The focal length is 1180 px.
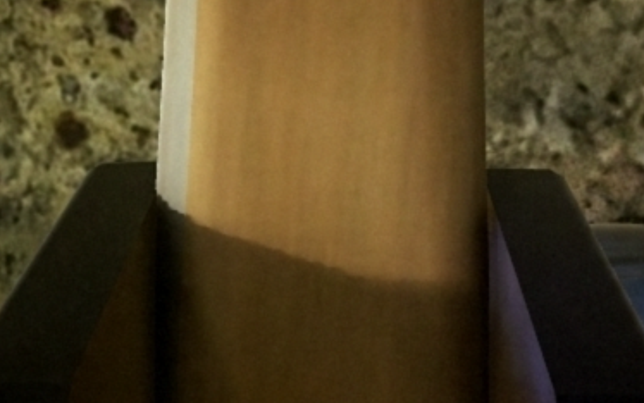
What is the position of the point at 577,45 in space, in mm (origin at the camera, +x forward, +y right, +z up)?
(376, 82, 50)

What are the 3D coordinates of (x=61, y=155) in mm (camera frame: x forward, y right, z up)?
(385, -85, 15)

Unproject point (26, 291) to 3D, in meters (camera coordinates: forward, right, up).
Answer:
(0.064, -0.016, -0.005)

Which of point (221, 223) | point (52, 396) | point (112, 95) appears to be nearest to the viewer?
point (52, 396)

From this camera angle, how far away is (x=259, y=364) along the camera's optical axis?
78 millimetres

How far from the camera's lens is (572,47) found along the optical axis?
1.234 ft

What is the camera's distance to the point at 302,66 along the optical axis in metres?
0.074

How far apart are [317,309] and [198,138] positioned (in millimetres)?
13

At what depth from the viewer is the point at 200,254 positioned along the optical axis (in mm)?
77

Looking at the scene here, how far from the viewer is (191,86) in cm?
7.5

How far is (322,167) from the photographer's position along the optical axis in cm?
7.5

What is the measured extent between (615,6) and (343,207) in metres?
0.314

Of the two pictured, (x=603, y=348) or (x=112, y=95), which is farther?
(x=112, y=95)

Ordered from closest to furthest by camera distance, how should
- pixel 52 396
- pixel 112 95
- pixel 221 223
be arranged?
pixel 52 396 → pixel 221 223 → pixel 112 95

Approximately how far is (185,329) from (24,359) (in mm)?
22

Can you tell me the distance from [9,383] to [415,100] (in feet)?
0.105

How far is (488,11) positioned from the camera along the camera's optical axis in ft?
1.207

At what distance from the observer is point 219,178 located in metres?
0.076

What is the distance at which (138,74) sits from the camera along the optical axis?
0.372 meters

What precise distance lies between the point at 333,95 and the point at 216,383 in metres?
0.020

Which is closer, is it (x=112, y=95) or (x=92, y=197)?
(x=92, y=197)

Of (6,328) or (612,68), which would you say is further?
(612,68)

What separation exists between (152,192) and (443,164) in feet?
0.065
